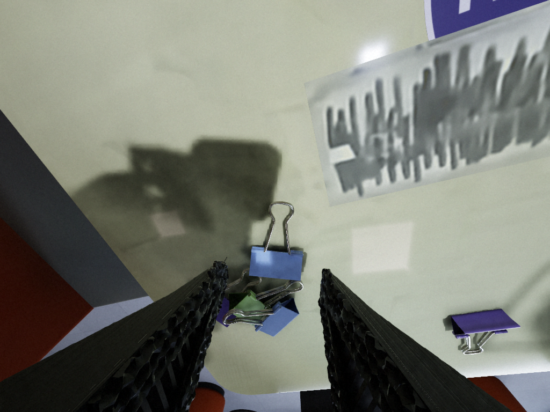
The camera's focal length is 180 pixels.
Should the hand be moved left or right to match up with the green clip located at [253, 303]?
Left

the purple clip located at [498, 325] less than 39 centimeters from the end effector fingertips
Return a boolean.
True

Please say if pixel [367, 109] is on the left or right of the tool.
Right

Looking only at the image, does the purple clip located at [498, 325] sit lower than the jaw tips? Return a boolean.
True

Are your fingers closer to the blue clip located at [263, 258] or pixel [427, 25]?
The blue clip located at [263, 258]

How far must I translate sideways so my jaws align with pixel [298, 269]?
Right: 1.5 centimeters

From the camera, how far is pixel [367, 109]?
About 8.4 centimeters

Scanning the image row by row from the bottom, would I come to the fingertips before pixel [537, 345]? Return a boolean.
False

